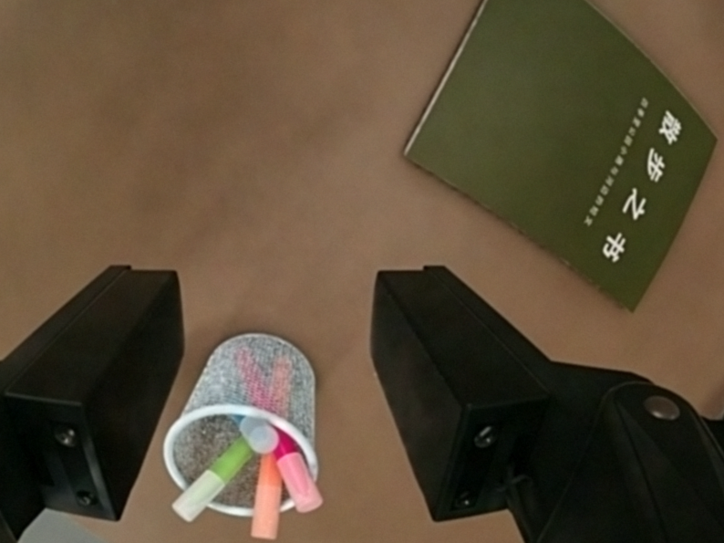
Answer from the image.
Q1. How much distance separates the camera from the mesh pen holder at (209, 373) in meters?
A1. approx. 0.263 metres

Q2. Compared to the spot at (555, 475), how much farther from the lens is the green book at (562, 120) in meters?
A2. approx. 0.224 metres

Q3. The spot at (50, 187) or the spot at (667, 267): which one is nearer the camera?
A3. the spot at (50, 187)

Q4. Which one is deeper in the image, the spot at (512, 234) or the spot at (142, 31)?
A4. the spot at (512, 234)

Q5. The spot at (341, 211) is how far from the camera in meters?
A5. approx. 0.284 metres

Q6. How far away does the spot at (314, 288) sit from the point where this was shot in meters?
A6. approx. 0.299 metres

Q7. Please give distance of the spot at (142, 31) from the mesh pen holder at (209, 373). [meters]
A7. approx. 0.234 metres

Q8. How far is the spot at (667, 267) from the green book at (562, 120) in meters?
A8. approx. 0.178 metres

